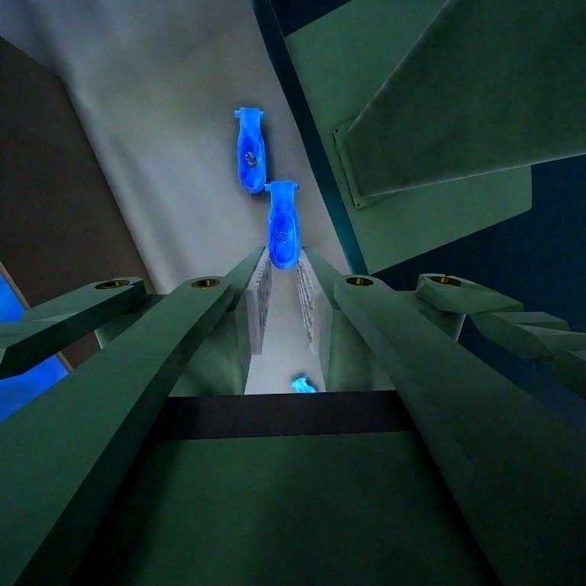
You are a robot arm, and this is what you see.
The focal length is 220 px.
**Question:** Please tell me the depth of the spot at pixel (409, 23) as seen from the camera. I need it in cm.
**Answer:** It's roughly 42.7 cm from the lens.

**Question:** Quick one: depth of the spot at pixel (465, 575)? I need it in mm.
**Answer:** That's 13 mm.

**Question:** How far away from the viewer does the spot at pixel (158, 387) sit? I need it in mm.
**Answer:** Maybe 22 mm.

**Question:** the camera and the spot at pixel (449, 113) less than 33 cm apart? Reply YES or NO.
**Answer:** YES

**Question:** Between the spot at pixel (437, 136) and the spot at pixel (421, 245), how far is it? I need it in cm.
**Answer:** Looks like 39.7 cm.

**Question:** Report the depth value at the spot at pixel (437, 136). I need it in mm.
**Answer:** The depth is 233 mm.

